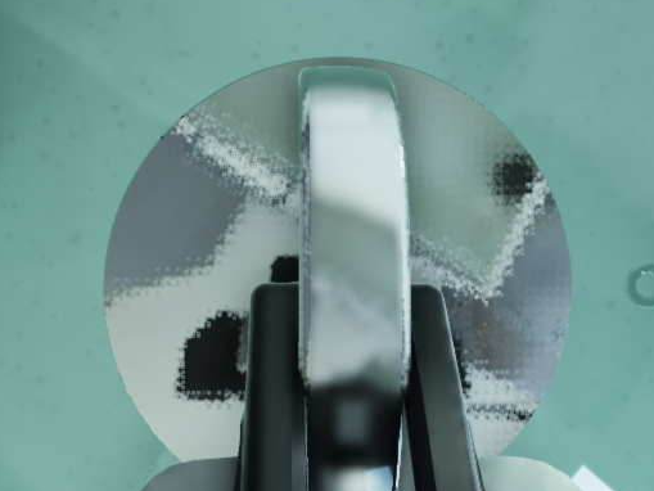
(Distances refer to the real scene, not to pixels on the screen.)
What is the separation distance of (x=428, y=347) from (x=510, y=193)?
0.041 m

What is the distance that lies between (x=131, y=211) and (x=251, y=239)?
1.9 centimetres

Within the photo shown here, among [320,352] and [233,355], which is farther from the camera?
[233,355]

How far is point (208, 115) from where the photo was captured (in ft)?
0.439

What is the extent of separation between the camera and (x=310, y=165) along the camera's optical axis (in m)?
0.102

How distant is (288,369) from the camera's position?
10.2cm

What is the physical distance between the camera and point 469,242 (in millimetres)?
136

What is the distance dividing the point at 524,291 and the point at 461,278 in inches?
0.42

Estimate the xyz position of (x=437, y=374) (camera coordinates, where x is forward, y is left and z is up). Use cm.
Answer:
(10.3, -1.3, -1.5)

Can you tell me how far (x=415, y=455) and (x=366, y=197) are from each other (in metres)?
0.029

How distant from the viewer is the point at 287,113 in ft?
0.438

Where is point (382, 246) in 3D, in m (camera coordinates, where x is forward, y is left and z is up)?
(0.099, -0.006, 0.000)

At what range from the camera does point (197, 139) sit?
0.134 metres

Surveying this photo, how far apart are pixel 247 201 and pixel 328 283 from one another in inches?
1.54

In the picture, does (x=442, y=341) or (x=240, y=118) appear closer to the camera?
(x=442, y=341)

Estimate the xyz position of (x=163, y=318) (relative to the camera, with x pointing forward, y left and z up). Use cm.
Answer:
(13.6, 2.5, -1.1)

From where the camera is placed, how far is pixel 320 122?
0.348ft

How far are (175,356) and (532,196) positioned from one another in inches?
2.41

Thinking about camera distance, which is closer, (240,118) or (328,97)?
(328,97)

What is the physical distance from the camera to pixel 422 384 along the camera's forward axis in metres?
0.102

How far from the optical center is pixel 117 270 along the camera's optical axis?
0.136m
